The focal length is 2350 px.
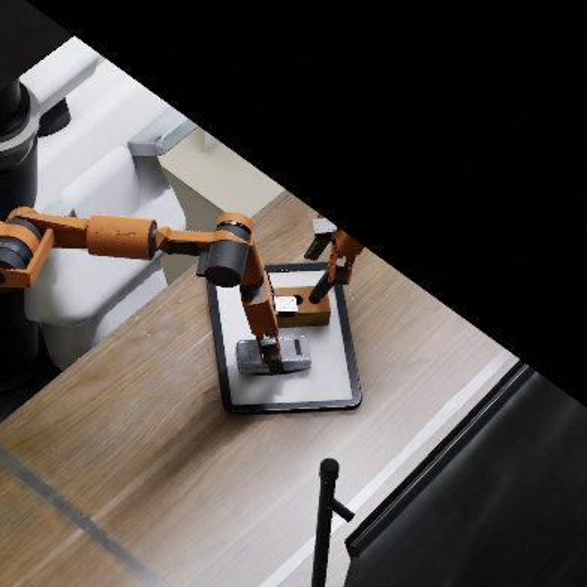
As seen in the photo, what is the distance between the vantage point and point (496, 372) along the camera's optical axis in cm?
367.1

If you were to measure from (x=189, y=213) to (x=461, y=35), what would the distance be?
10.034ft

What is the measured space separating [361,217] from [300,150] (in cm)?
7.2

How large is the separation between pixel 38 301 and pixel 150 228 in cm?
66.0

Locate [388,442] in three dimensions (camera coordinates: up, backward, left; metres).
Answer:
(-0.226, -3.574, -0.144)

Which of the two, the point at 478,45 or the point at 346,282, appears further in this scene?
the point at 346,282

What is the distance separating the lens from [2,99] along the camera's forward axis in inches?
141.74

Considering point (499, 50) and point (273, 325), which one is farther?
point (273, 325)

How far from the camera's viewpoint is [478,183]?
1.803 m

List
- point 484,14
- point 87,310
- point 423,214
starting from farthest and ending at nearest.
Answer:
1. point 87,310
2. point 484,14
3. point 423,214

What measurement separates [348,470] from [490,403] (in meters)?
0.967

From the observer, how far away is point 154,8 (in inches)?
74.24

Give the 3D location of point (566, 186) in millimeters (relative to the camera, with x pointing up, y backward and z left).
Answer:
(82, -1809, -209)

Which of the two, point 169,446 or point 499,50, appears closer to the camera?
point 499,50

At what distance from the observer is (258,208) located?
4.952 m

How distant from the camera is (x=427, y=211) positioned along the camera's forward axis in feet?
5.845

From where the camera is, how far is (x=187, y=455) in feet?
11.572

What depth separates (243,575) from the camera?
3.410 metres

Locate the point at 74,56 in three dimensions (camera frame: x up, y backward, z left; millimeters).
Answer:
(383, -3793, 354)

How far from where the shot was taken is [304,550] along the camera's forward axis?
11.304 ft

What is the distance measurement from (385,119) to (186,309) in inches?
74.02

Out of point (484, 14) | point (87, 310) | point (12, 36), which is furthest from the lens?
point (87, 310)

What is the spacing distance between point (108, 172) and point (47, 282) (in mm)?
209
